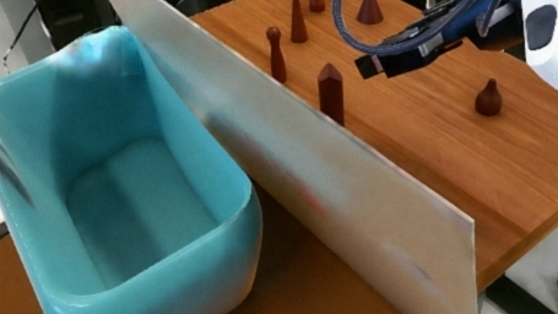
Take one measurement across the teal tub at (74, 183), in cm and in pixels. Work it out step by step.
Real span ≈ 21.3 cm
Edges: (17, 248), (220, 144)
Span in the image = √((220 − 17)² + (248 − 144)²) = 228 px
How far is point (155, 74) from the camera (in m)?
0.723
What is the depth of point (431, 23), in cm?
50.6
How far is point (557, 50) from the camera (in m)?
0.408
